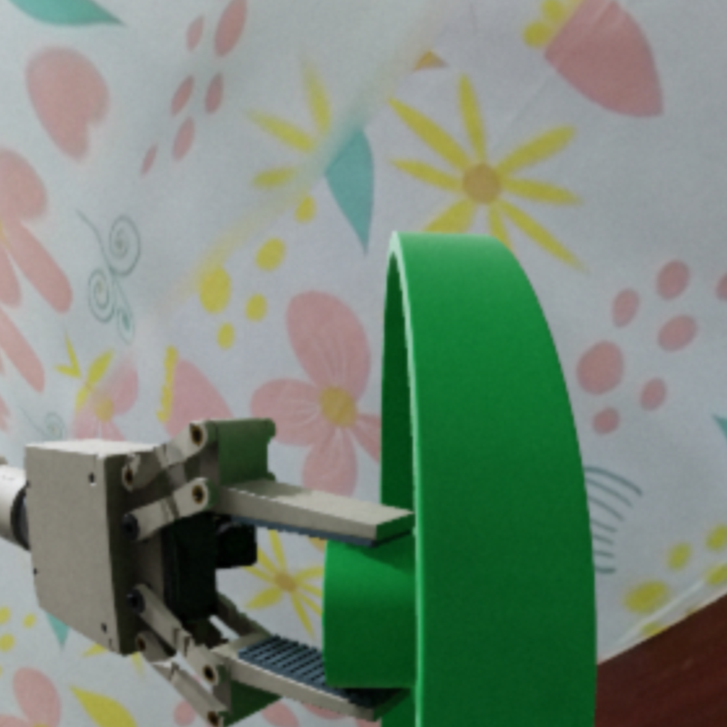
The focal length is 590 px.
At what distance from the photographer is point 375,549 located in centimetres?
14.9

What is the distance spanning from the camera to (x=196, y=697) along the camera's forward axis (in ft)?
0.573

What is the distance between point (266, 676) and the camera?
0.163 metres

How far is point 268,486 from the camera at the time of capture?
0.589ft

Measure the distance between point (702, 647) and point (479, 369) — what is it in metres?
0.368

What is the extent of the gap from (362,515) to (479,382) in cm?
8.4

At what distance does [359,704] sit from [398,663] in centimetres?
2.3

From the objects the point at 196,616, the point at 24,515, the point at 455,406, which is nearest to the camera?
the point at 455,406

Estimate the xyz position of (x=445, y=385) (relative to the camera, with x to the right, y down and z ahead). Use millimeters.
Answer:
(11, 3, 77)

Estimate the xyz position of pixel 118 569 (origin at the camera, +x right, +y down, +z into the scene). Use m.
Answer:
(-0.094, 0.076, 0.199)

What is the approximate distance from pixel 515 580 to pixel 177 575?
164 mm

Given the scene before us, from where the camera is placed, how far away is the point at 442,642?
60 millimetres

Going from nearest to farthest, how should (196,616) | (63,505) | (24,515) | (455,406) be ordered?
(455,406) < (196,616) < (63,505) < (24,515)

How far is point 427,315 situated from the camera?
8.7cm

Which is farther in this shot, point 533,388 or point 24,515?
point 24,515

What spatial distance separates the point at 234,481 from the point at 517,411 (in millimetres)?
126

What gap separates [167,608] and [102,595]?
32 millimetres

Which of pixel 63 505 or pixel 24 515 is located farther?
pixel 24 515

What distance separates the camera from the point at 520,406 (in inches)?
2.96

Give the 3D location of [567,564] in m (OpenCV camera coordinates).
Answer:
(0.024, 0.023, 0.064)

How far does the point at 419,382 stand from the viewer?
0.078m

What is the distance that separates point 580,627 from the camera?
6.0 centimetres
